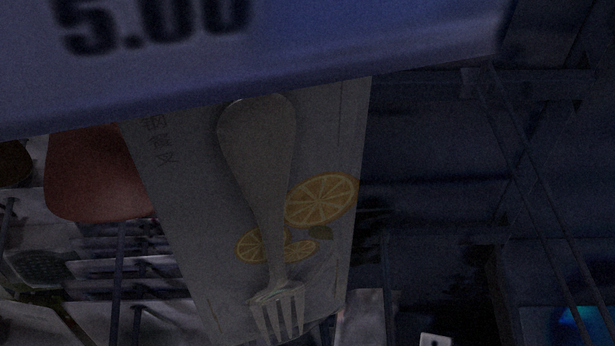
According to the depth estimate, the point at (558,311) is 84.2 cm from the camera.
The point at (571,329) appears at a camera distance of 82.8 cm.
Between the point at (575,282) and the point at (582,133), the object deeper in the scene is the point at (575,282).
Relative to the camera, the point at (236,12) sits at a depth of 7.9 cm.
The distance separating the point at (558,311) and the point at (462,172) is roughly 24.8 cm.
